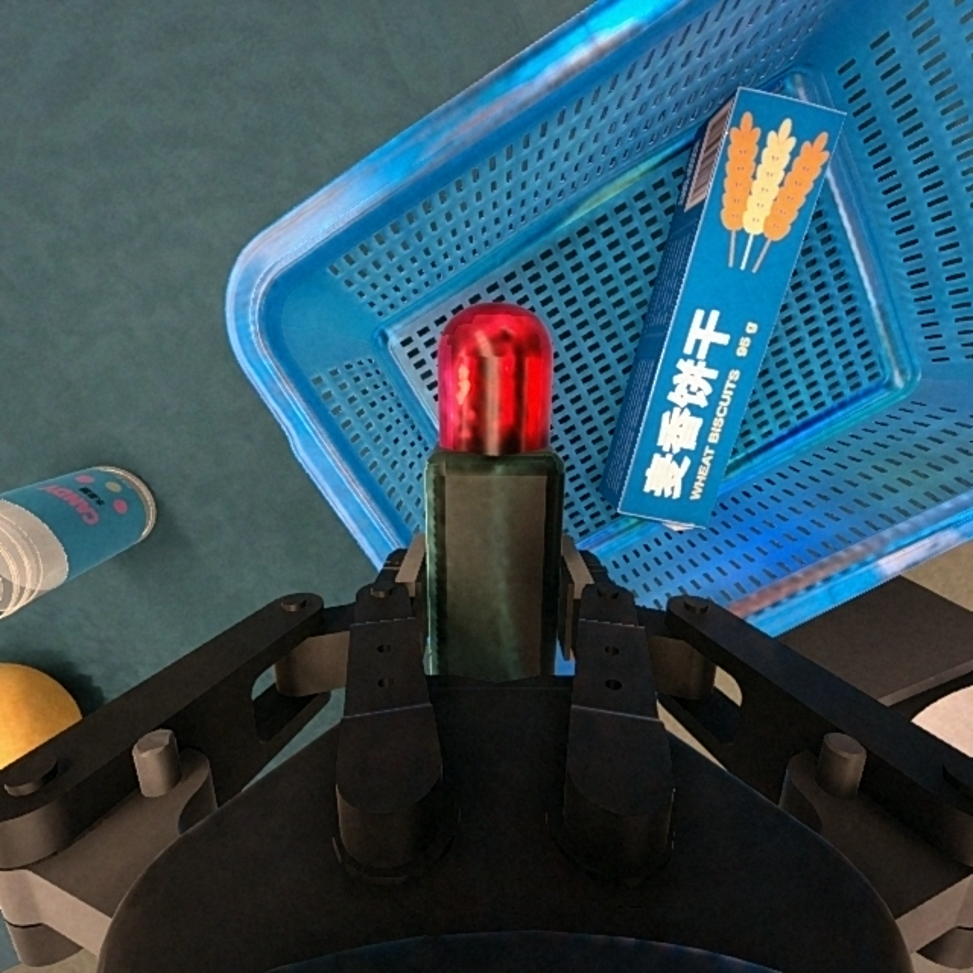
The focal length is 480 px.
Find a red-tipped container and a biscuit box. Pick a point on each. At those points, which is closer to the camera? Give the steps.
Red-tipped container: pixel (510, 543), depth ≈ 12.1 cm
Biscuit box: pixel (739, 231), depth ≈ 23.1 cm
Compare the depths: 12.1 < 23.1
Closer: red-tipped container
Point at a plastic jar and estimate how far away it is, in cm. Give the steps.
Position in the image: (44, 554)
Edges: (35, 483), (84, 571)
Size in pixels = √((84 − 35)² + (571 − 483)²) = 101 px
Actual size ≈ 5.2 cm
Distance = focal length × actual size ÷ size in pixels = 480 × 5.2 ÷ 101 = 24.7 cm
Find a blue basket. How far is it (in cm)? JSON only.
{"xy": [282, 294], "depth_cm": 19.0}
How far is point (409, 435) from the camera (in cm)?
26.6
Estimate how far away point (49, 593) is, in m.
0.33
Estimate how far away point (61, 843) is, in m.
0.06
